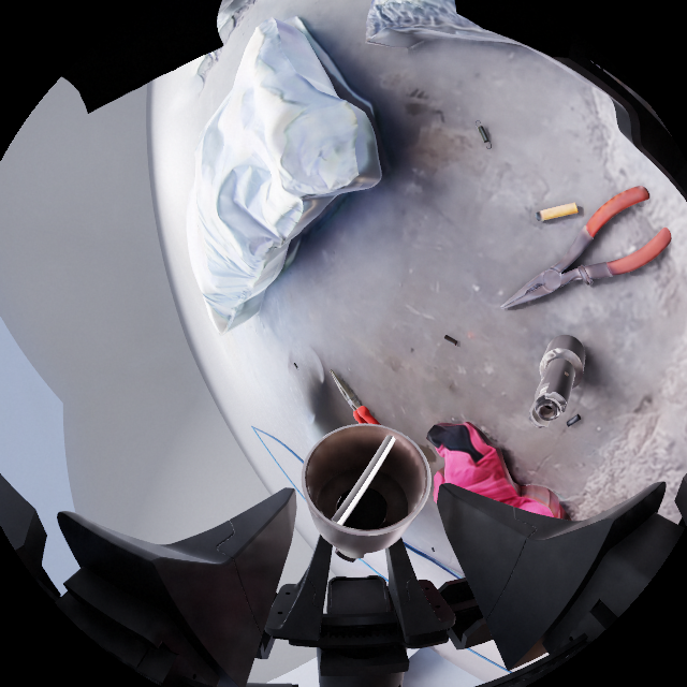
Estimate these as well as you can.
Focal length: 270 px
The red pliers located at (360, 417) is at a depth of 18.9 in.
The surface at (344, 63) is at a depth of 7.8 in.
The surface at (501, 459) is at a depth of 10.1 in.
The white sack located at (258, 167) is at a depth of 10.1 in.
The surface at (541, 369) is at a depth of 6.9 in.
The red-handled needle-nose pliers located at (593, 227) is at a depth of 4.6 in.
